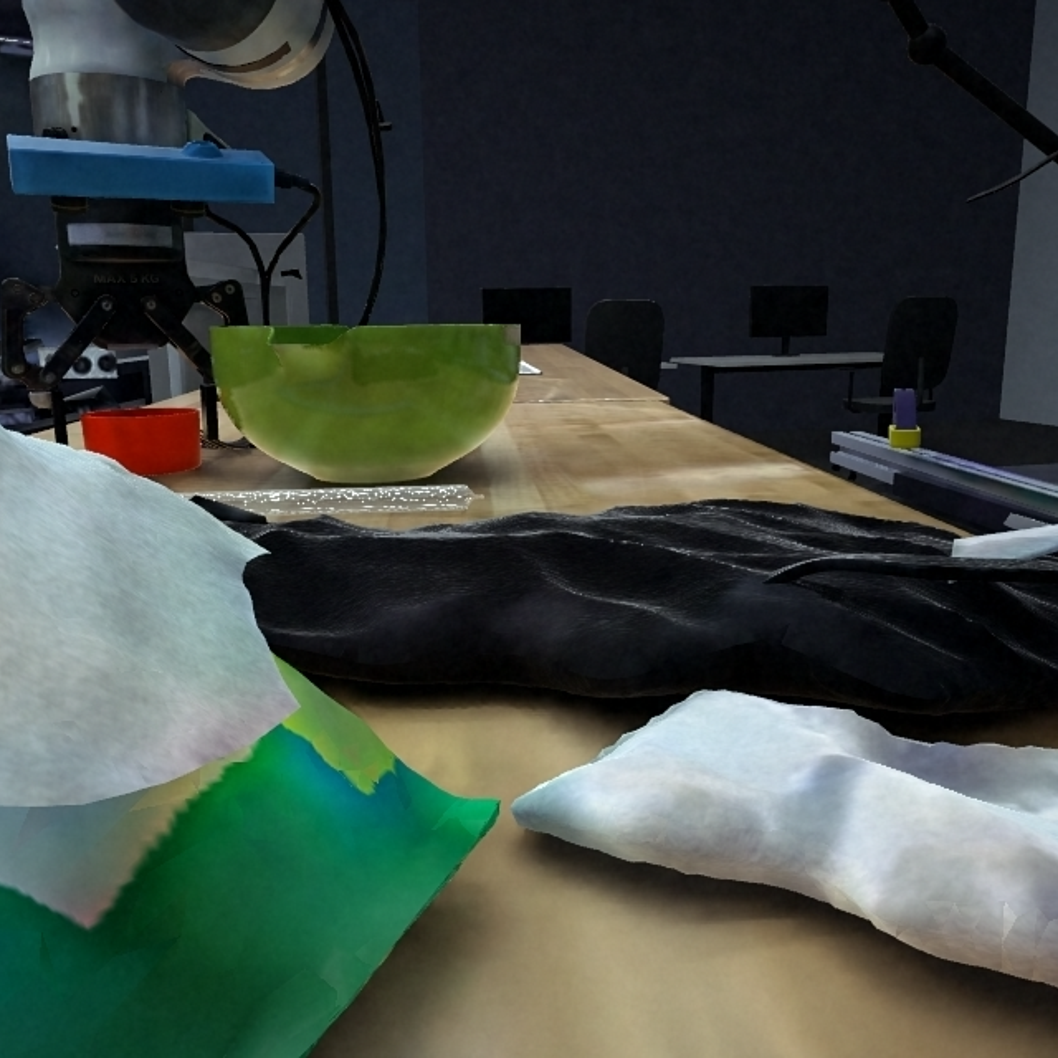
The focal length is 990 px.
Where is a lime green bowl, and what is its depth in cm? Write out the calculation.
Location: (412, 432)
Edge pixels: (221, 404), (512, 402)
Apparent size = sqrt((512 - 221)^2 + (404 - 402)^2) = 291 px
Physical size: about 16.4 cm
Distance from the camera = focal length * physical size / apparent size = 990 * 16.4 / 291 = 55.8 cm
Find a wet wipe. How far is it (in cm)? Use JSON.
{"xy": [90, 640], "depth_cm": 9.7}
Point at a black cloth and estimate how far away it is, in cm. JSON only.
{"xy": [992, 605], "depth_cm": 25.1}
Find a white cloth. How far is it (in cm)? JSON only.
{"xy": [1047, 885], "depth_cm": 13.1}
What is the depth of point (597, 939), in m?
0.16
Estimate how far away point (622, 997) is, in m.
0.14
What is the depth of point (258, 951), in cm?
12.0
